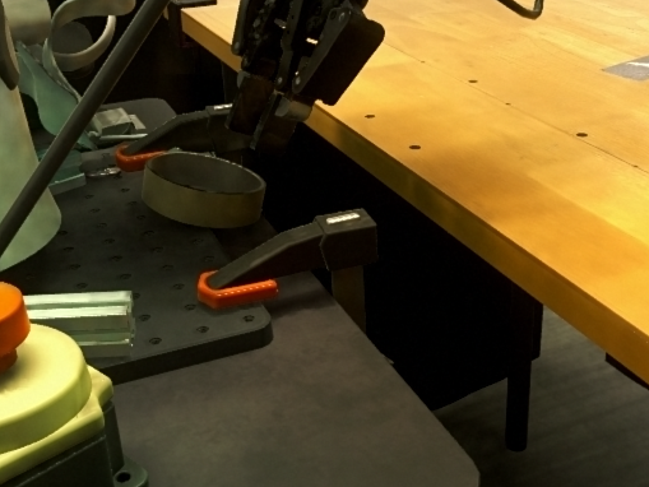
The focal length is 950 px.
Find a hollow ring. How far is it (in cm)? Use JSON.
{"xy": [196, 212], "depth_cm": 60.6}
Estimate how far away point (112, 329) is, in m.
0.472
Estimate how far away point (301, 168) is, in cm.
148.1
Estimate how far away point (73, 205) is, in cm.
64.9
